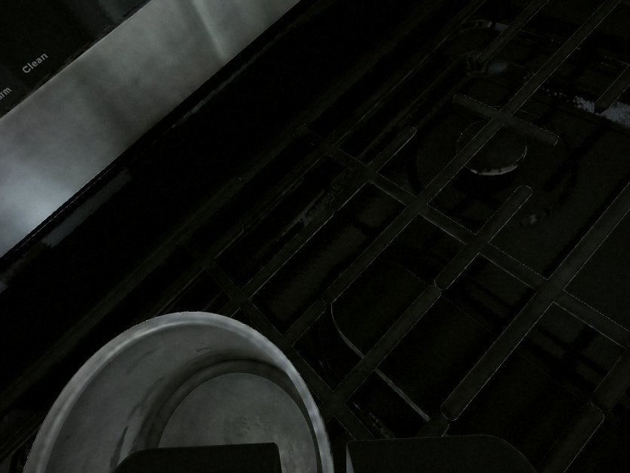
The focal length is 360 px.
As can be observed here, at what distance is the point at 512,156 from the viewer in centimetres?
32.3

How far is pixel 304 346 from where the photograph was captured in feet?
1.030

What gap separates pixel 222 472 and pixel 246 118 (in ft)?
1.105

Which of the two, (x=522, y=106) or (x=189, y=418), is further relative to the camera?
(x=522, y=106)

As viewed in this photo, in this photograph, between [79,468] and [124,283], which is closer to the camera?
[79,468]

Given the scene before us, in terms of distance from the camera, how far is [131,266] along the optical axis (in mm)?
312

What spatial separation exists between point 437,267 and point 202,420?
220 millimetres

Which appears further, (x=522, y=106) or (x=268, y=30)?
(x=522, y=106)

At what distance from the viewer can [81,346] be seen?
32.2cm

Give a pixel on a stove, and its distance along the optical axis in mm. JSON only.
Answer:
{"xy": [8, 389], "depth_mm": 282}

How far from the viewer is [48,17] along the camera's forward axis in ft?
0.636

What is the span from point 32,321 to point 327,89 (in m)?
0.344

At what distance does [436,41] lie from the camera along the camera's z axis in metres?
0.355

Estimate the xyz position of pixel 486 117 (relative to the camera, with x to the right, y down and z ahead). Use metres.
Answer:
(0.141, -0.099, 0.309)

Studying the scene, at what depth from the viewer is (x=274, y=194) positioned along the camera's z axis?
0.314 m

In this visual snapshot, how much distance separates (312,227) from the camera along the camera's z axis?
0.292 m

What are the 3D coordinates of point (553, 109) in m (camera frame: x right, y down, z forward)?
(0.233, -0.125, 0.371)

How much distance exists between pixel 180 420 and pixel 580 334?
11.62 inches
